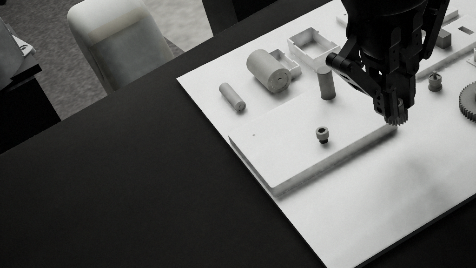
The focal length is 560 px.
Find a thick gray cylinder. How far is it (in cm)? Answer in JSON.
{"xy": [274, 74], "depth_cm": 65.6}
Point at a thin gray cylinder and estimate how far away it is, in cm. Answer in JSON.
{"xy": [236, 102], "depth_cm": 65.9}
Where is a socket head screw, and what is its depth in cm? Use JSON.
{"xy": [322, 131], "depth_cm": 57.0}
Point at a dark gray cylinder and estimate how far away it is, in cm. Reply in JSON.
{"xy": [328, 82], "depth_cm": 60.4}
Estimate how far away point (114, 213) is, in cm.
60.3
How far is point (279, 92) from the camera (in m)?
0.67
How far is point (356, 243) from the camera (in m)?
0.49
